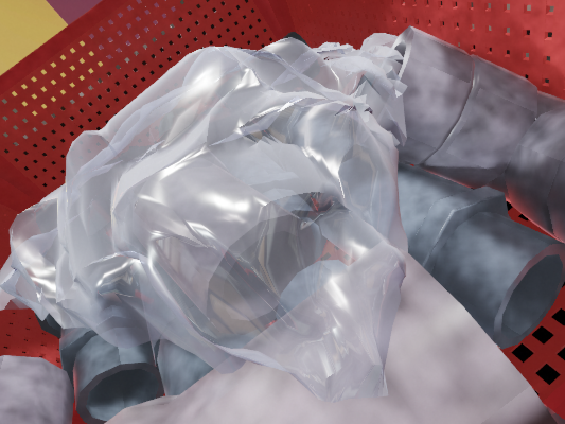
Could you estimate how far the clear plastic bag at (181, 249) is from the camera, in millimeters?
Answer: 40 mm.
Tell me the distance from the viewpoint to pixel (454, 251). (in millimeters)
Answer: 101 mm.
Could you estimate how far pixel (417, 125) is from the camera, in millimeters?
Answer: 114 mm.
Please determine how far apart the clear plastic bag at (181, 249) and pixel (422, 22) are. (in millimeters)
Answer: 170 mm.
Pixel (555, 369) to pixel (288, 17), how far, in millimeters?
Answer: 272 mm.
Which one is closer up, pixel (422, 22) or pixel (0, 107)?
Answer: Pixel (422, 22).
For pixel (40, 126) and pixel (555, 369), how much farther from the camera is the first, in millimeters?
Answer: 176 mm.
